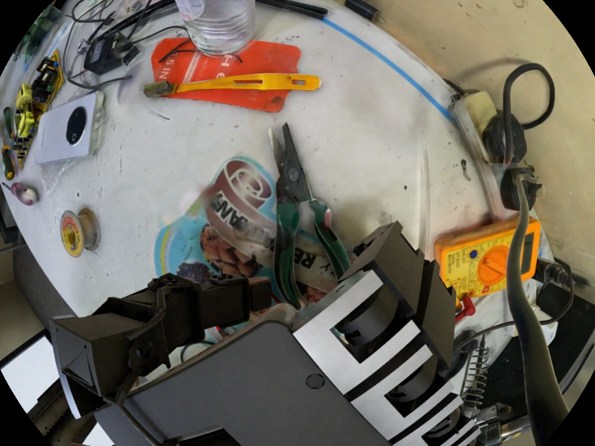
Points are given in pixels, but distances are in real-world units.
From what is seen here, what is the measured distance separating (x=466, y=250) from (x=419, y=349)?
174 mm

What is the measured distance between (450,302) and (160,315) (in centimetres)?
13.5

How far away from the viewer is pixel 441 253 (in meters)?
0.182

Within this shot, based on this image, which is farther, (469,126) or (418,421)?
(469,126)

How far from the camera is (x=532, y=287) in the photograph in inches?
7.50

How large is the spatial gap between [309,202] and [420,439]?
0.555 ft

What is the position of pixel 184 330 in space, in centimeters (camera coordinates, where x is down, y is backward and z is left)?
(6.7, -11.9, 7.0)

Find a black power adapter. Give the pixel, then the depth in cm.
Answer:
[100, 60], 14.1 cm

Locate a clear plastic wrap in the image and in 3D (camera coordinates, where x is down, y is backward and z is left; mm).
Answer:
(50, 176), at (-68, -187, 360)

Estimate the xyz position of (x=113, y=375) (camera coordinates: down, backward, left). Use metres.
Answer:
(0.058, -0.053, 0.070)

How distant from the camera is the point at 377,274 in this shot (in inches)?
2.78

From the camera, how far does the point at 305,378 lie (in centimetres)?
5.5

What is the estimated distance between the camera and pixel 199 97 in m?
0.180

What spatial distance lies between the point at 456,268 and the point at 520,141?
146 mm

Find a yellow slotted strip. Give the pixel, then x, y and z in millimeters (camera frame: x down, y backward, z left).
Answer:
[224, 82], at (-129, -175, 67)

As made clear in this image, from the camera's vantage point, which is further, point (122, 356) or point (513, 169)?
point (513, 169)

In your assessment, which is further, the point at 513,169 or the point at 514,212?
the point at 514,212

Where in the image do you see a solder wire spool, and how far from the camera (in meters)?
[83,227], 0.182 meters

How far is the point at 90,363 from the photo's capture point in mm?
45

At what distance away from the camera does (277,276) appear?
0.192 meters

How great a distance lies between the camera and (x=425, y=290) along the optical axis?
86 mm
